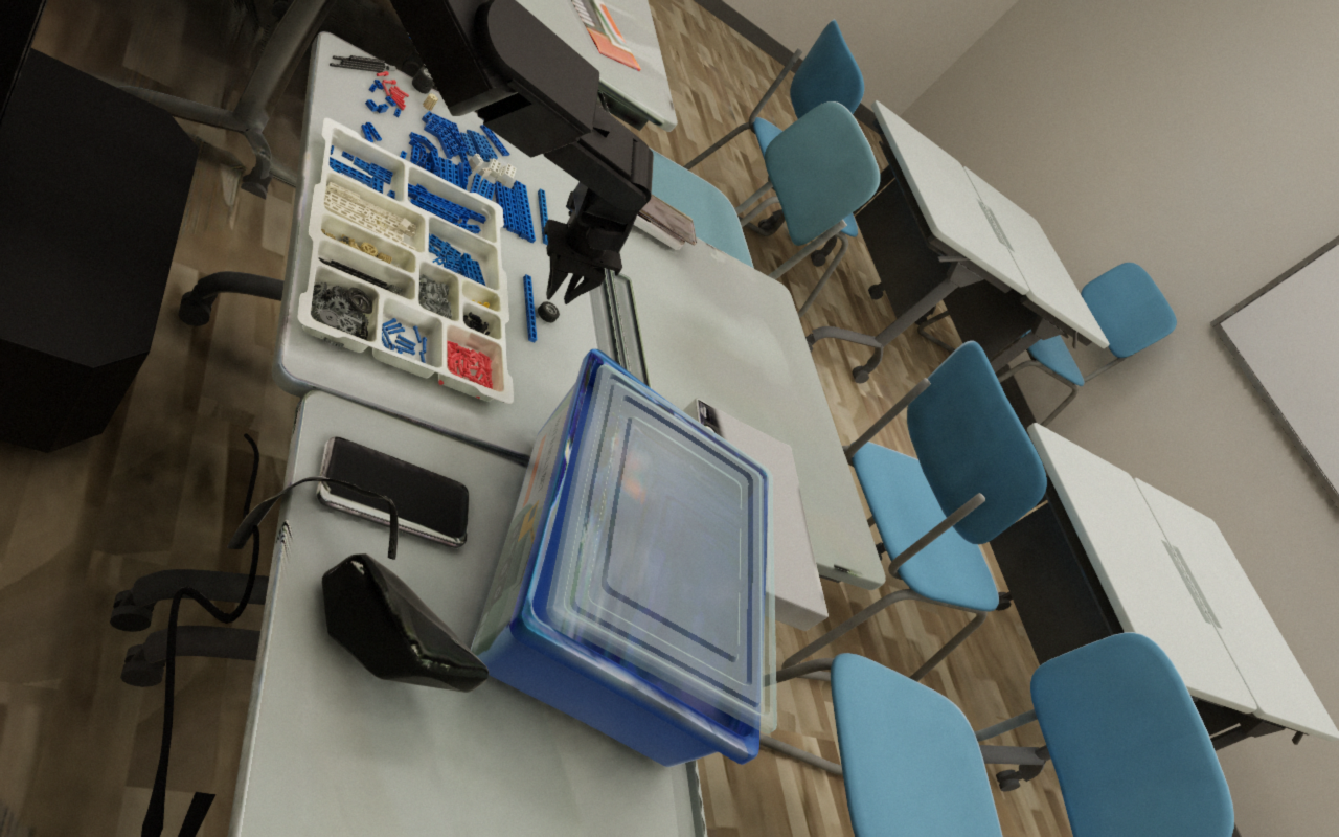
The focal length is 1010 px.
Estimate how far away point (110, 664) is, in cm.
139.1
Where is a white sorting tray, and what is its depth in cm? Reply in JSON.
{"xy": [383, 299], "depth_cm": 118.7}
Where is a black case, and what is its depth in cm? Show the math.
Pixel: (379, 612)
Edge pixels: (365, 668), (427, 605)
Apparent size = √((427 - 365)² + (668 - 605)²) = 88 px
True size ≈ 7.6 cm
Distance = focal length × true size / apparent size = 1010 × 7.6 / 88 = 87.2 cm
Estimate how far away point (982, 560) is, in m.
2.445
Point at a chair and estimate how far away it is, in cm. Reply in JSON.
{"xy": [952, 485], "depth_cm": 210.3}
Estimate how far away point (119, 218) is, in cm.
152.7
